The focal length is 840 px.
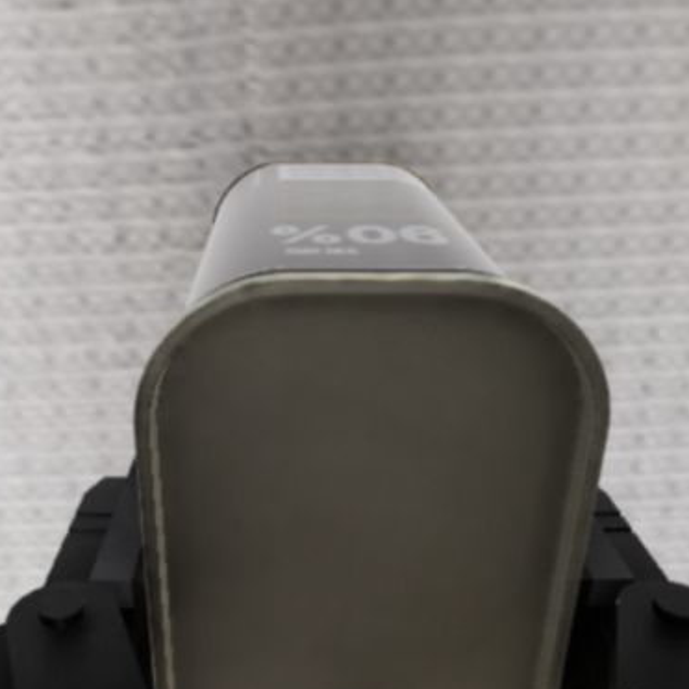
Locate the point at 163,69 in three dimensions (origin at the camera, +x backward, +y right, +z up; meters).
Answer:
(-0.200, -0.042, 0.064)

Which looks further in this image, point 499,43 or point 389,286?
point 499,43

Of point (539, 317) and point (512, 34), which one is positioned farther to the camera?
point (512, 34)

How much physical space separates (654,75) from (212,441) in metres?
0.163

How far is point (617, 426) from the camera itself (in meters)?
0.243

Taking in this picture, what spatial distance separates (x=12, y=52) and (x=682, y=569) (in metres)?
0.236

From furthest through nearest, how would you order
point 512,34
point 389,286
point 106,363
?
1. point 106,363
2. point 512,34
3. point 389,286

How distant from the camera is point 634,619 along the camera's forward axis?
0.092 meters

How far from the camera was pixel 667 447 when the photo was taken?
0.809 ft

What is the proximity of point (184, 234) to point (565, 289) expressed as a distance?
100mm

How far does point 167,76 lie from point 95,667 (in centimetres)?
15.4

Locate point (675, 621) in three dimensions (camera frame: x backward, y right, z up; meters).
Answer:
(-0.091, 0.035, -0.030)

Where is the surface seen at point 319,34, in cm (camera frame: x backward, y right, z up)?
(-20.0, -0.6, 7.1)

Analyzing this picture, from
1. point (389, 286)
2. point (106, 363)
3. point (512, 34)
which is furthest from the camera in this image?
point (106, 363)

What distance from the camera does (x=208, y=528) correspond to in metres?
0.097

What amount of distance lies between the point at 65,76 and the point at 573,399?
0.506 feet

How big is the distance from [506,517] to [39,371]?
6.38 inches

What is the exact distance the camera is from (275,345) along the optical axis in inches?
3.51

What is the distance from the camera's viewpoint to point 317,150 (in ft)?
0.687

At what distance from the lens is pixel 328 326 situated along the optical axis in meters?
0.089

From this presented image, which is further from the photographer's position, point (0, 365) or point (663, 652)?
point (0, 365)

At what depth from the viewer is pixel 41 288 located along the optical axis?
0.708 feet

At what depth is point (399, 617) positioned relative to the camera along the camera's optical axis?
10.3 centimetres
